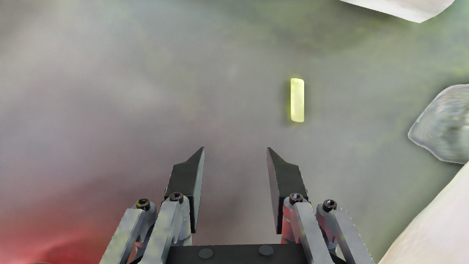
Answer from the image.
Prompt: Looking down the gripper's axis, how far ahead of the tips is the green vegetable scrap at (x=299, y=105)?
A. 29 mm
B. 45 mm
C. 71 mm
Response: B. 45 mm

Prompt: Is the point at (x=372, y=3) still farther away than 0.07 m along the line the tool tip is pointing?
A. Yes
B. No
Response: B. No

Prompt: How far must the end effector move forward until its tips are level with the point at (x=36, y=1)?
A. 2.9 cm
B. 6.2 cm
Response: B. 6.2 cm

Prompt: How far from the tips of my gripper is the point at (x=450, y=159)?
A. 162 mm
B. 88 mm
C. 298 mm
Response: A. 162 mm

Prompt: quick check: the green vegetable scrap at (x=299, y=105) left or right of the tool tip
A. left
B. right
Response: B. right

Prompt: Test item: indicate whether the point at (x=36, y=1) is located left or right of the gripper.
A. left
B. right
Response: A. left

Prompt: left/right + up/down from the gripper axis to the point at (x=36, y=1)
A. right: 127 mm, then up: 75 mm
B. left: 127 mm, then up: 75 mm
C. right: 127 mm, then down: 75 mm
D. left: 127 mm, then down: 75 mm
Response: B. left: 127 mm, then up: 75 mm

